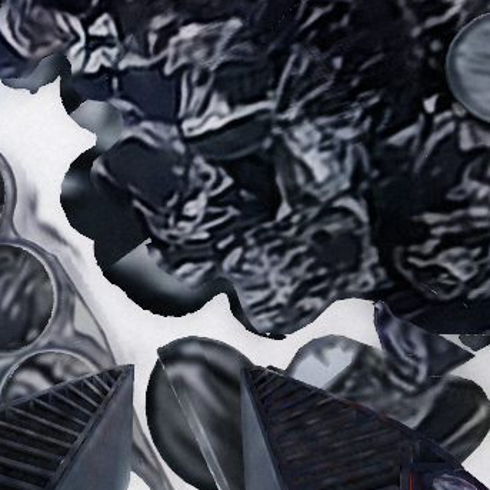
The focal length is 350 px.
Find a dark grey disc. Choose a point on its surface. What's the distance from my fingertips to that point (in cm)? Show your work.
Where the fingertips would meet: pixel (210, 416), depth ≈ 8.4 cm
Dark grey disc: pixel (199, 382), depth ≈ 7.8 cm
Forward = object depth - fingertip depth = 7.8 - 8.4 = -0.6 cm
Right of the fingertips ≈ -0.3 cm
Down from the fingertips ≈ -1.2 cm
Distance = √(forward² + right² + down²) = √((-0.6)² + (-0.3)² + (-1.2)²) = 1.4 cm
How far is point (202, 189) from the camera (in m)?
0.12
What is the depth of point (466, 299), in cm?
12.2
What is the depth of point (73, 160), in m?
0.13
